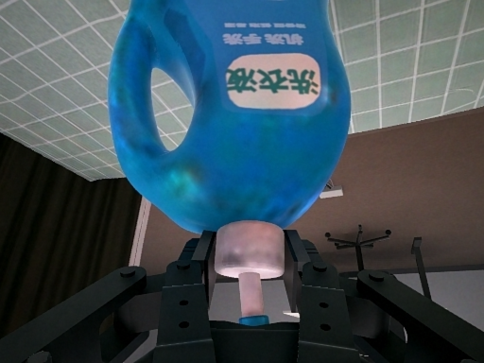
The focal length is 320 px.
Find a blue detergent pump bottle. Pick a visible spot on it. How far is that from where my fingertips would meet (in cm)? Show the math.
Where the fingertips would meet: at (249, 252), depth ~ 15.4 cm
Blue detergent pump bottle: at (290, 93), depth ~ 14.4 cm
Ahead = object depth - fingertip depth = 14.4 - 15.4 = -1.0 cm
Right of the fingertips ~ 1.8 cm
Down from the fingertips ~ -7.4 cm
Straight-line distance = sqrt(ahead**2 + right**2 + down**2) = sqrt((-1.0)**2 + 1.8**2 + (-7.4)**2) = 7.7 cm
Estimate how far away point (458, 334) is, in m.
0.08
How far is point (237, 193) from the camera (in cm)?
13.4
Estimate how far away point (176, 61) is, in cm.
19.5
